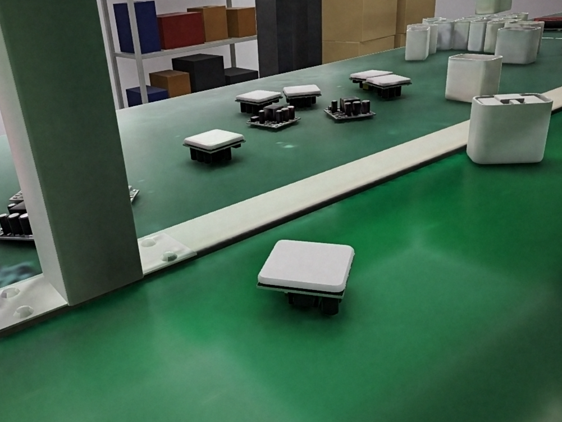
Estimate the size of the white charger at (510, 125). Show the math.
True size ≈ 4.8 cm
Edges: (510, 94), (510, 163)
Size in the image = 163 - 94 = 69 px
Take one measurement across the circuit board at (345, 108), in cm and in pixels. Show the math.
True size ≈ 4.8 cm
Edges: (323, 111), (369, 105)
Size in the image = sqrt((369 - 323)^2 + (111 - 105)^2) = 46 px
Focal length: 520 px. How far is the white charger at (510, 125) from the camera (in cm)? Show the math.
Distance = focal length * true size / size in the image = 520 * 4.8 / 69 = 36.2 cm
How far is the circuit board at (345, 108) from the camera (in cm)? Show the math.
Distance = focal length * true size / size in the image = 520 * 4.8 / 46 = 54.3 cm
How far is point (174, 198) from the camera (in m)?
0.360
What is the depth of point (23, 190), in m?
0.244
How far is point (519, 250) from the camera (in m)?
0.258
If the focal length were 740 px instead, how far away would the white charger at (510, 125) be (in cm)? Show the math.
Distance = focal length * true size / size in the image = 740 * 4.8 / 69 = 51.5 cm
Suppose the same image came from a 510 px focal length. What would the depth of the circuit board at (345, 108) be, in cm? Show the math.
Distance = focal length * true size / size in the image = 510 * 4.8 / 46 = 53.2 cm
